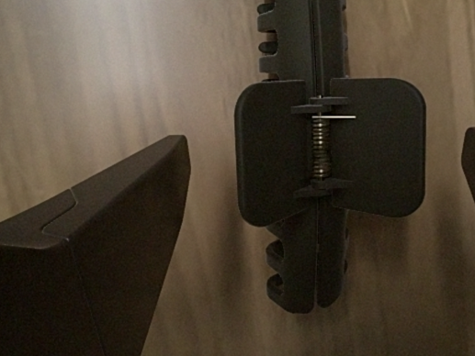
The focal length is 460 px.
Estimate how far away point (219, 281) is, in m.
0.16
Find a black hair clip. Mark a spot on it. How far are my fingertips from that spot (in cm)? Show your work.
Where the fingertips would meet: pixel (325, 151), depth ≈ 11.2 cm
Black hair clip: pixel (378, 149), depth ≈ 11.1 cm
Ahead = object depth − fingertip depth = 11.1 − 11.2 = -0.1 cm
Right of the fingertips ≈ 1.3 cm
Down from the fingertips ≈ -0.1 cm
Straight-line distance = √(ahead² + right² + down²) = √((-0.1)² + 1.3² + (-0.1)²) = 1.3 cm
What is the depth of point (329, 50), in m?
0.12
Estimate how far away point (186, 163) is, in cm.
10.9
